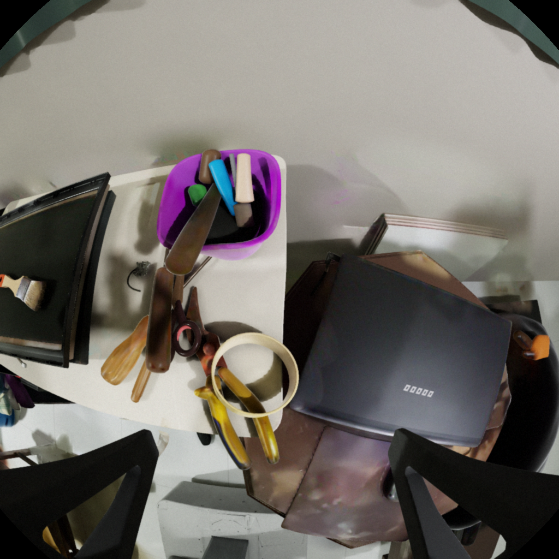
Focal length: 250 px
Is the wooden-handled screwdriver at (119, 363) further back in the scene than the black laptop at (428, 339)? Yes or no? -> No
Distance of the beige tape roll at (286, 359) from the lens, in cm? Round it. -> 25
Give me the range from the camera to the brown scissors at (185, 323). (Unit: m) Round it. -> 0.25
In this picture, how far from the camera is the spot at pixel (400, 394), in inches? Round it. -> 11
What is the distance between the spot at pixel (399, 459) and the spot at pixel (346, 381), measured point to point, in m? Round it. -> 0.24
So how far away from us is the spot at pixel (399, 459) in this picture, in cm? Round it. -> 6
